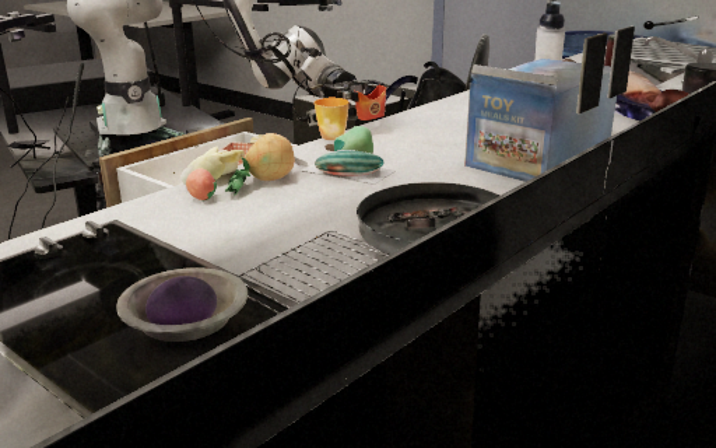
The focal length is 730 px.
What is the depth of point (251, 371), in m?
0.723
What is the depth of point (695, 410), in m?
2.137
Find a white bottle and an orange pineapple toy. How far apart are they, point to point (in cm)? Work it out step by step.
White bottle: pixel (550, 30), depth ≈ 203.1 cm
Orange pineapple toy: pixel (271, 165), depth ≈ 137.2 cm
Difference in the image plane ≈ 81.7 cm
Depth difference = 203.1 - 137.2 = 65.9 cm
Straight-line distance = √(difference in the image plane² + depth difference²) = √(81.7² + 65.9²) = 105.0 cm
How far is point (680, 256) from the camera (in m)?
1.933
